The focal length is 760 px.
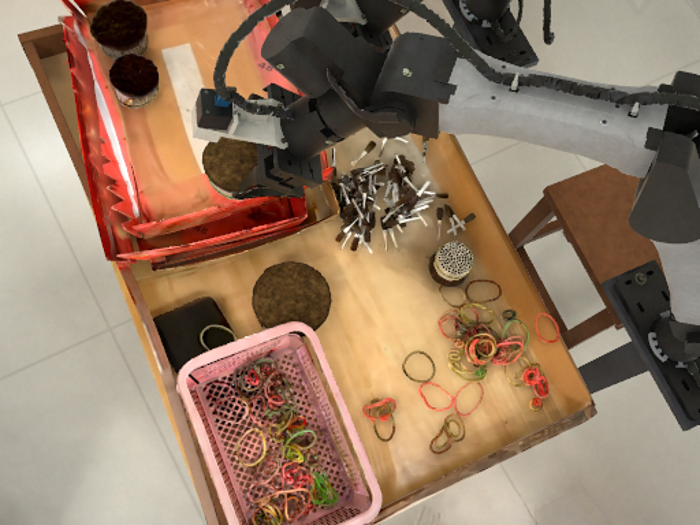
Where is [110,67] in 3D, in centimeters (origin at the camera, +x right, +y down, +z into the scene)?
(-30.1, -24.4, 94.9)

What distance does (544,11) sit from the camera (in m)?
1.010

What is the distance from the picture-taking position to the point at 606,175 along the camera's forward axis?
1431mm

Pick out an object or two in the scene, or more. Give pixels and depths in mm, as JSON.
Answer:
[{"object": "pink plastic basket", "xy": [270, 350], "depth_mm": 875}, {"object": "red tray", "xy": [175, 242], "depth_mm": 894}]

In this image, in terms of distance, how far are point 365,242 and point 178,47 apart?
0.347 m

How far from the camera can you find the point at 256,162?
0.814 m

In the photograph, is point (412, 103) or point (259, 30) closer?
point (412, 103)

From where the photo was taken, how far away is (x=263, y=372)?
879 mm

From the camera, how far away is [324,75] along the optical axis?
679 mm

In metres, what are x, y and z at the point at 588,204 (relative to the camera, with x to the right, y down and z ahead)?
(0.443, -0.108, 1.406)

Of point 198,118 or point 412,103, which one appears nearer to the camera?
point 412,103

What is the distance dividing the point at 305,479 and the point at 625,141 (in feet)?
1.651

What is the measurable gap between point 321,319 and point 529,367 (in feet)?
0.876

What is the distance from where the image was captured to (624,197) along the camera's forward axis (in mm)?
1420

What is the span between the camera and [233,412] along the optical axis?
0.867 meters

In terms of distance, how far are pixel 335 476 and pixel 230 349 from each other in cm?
19.1

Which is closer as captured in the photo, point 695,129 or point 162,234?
point 695,129

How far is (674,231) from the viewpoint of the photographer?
2.172 ft
